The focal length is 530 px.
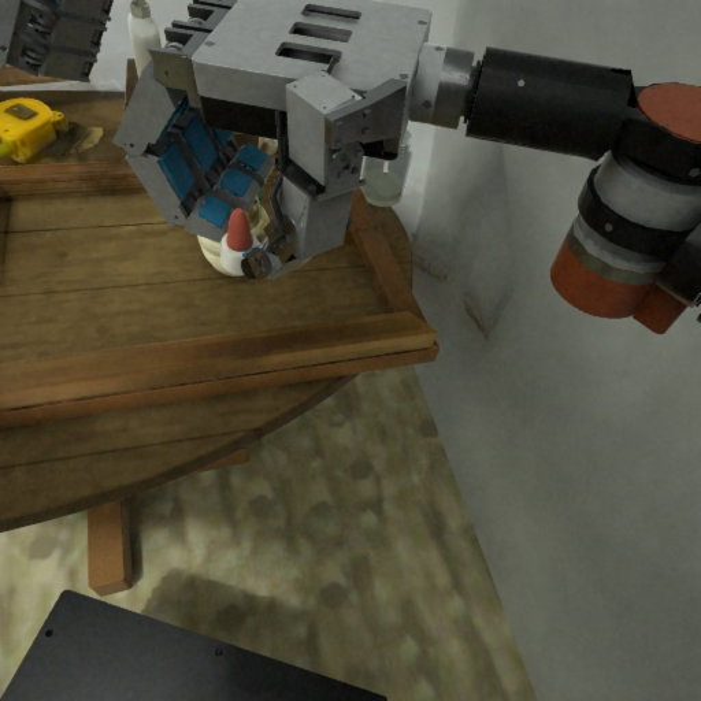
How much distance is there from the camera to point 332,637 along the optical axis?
1.148 m

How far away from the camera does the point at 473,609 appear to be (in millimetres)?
1216

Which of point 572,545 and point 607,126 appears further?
point 572,545

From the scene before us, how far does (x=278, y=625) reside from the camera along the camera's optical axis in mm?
1149

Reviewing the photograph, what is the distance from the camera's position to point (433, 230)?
1322 millimetres

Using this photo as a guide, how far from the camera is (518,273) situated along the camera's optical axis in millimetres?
947

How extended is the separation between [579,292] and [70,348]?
0.530 m

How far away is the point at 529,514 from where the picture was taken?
106.5 cm

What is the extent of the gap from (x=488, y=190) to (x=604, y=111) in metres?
0.763

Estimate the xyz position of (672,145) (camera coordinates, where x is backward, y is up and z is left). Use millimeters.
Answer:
(-271, 104, -164)

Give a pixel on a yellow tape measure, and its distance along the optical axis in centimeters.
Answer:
[45,128], 77.4 centimeters

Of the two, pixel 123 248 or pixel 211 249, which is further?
pixel 123 248

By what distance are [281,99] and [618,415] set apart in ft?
2.161

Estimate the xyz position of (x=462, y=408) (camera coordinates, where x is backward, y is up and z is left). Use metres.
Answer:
(-1.314, -0.144, -0.276)

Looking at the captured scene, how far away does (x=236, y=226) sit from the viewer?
13.89 inches

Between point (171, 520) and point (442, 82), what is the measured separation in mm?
1204

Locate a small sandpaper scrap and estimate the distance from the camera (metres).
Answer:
(82,140), 0.821 metres

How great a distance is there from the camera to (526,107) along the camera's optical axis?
28.1 cm

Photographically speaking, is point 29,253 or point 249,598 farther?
point 249,598
